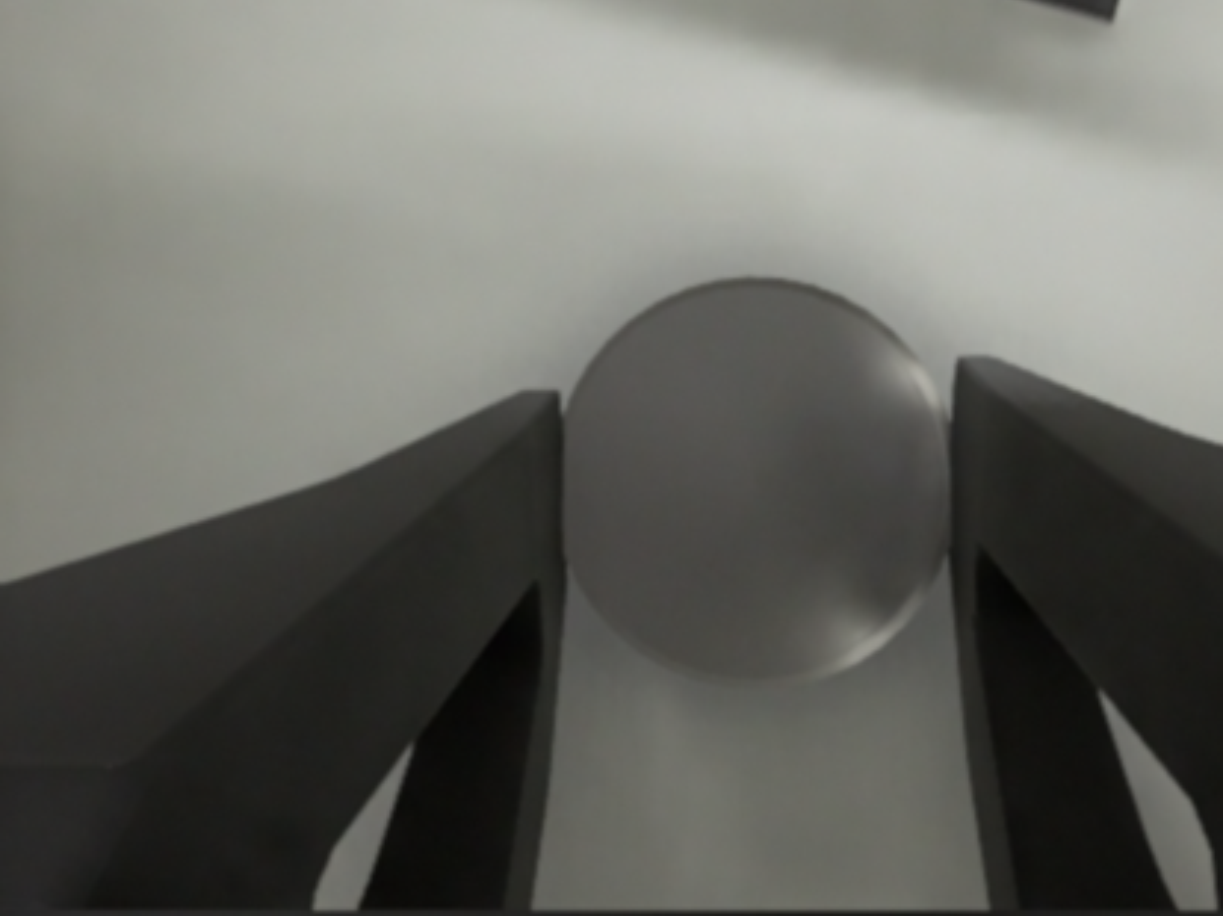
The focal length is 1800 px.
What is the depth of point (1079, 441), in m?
0.084
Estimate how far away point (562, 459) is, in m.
0.122
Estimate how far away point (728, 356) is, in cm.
12.3
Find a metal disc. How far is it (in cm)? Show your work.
Pixel: (807, 500)
Edges: (757, 278), (757, 688)
Size in the image = 688 - 278 = 410 px
Actual size ≈ 2.8 cm
Depth = focal length * actual size / size in the image = 1800 * 2.8 / 410 = 12.3 cm
